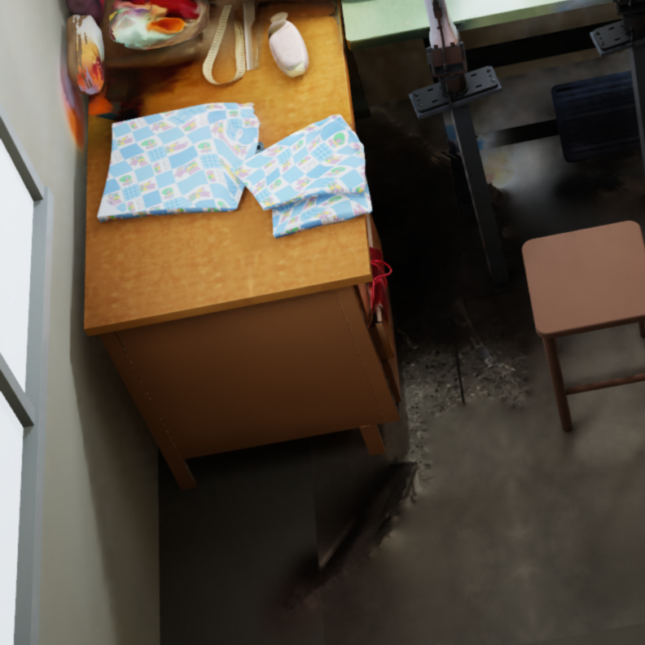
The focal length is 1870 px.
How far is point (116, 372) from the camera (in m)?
4.59
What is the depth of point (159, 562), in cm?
464.9
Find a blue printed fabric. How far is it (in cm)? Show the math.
Location: (313, 160)
Endpoints: (257, 200), (363, 144)
Span in the image = sqrt((363 - 257)**2 + (200 - 144)**2) = 120 px
Physical span ~ 27.5 cm
Distance = focal length * physical span / span in the image = 1870 * 27.5 / 120 = 428.5 cm
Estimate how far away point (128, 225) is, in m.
4.38
